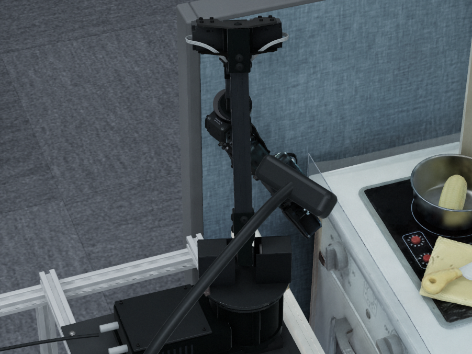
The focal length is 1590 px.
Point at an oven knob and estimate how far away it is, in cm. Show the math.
Location: (333, 259)
Opposite edges: (336, 240), (336, 271)
Apparent size = 271 - 240 = 31 px
Physical size ≈ 4.2 cm
Depth = focal length · physical size / apparent size = 1590 · 4.2 / 31 = 215.4 cm
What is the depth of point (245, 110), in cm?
178.5
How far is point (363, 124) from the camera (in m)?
2.243
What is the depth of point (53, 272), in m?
1.990
